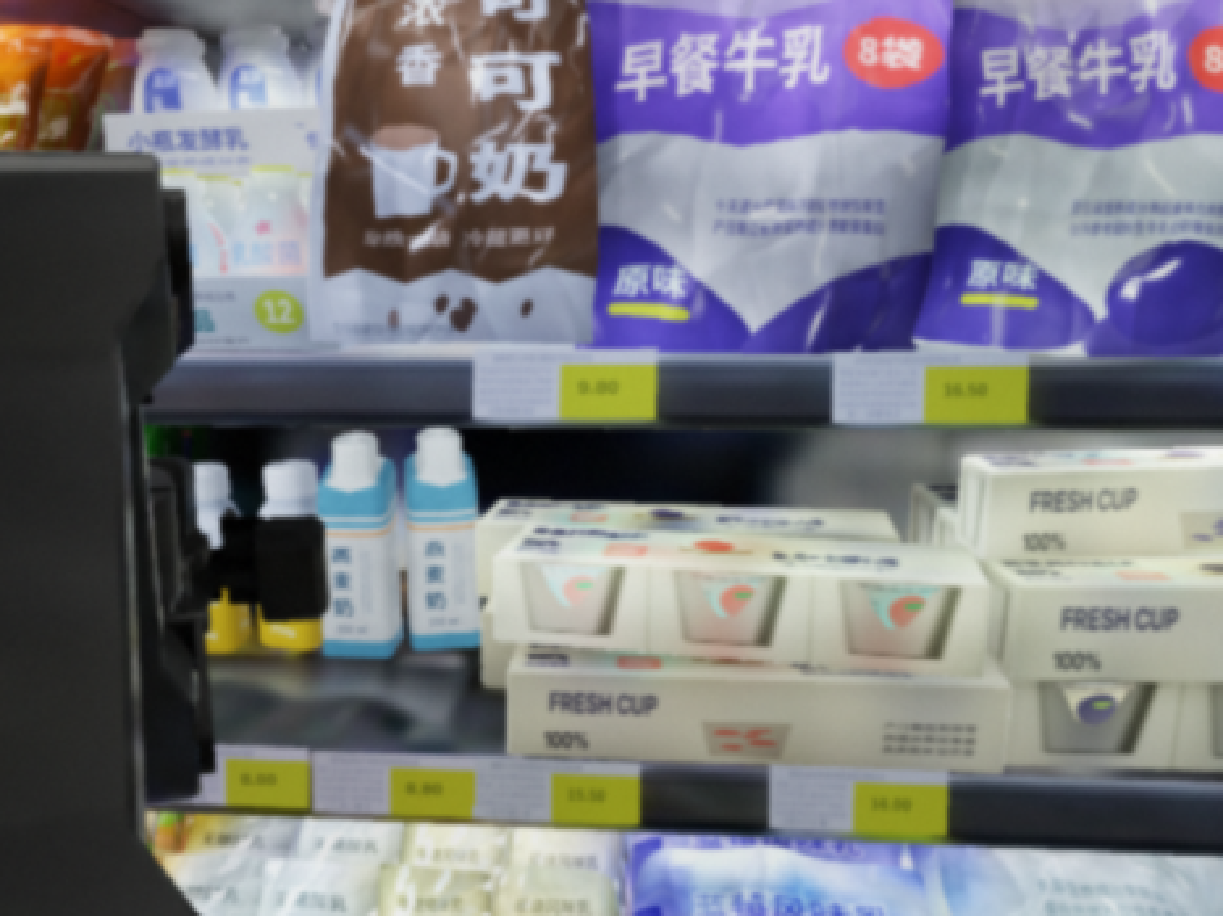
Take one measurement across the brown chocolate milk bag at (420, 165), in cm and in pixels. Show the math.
Physical size ≈ 14.2 cm
Opposite edges: (315, 165), (595, 165)
Apparent size = 595 - 315 = 280 px
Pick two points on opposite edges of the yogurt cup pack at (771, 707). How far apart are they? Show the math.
Physical size ≈ 26.9 cm
Opposite edges: (506, 697), (1010, 716)
Apparent size = √((1010 - 506)² + (716 - 697)²) = 504 px
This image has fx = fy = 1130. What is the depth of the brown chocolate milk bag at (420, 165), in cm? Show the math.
Depth = focal length · physical size / apparent size = 1130 · 14.2 / 280 = 57.3 cm
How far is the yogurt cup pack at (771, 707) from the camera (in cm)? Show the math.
Depth = focal length · physical size / apparent size = 1130 · 26.9 / 504 = 60.3 cm
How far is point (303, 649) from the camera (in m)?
0.814
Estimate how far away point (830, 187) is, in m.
0.541
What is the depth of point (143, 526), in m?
0.457
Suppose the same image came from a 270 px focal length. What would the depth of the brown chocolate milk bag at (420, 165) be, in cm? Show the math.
Depth = focal length · physical size / apparent size = 270 · 14.2 / 280 = 13.7 cm
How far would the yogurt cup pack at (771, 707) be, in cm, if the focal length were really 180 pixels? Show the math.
Depth = focal length · physical size / apparent size = 180 · 26.9 / 504 = 9.6 cm
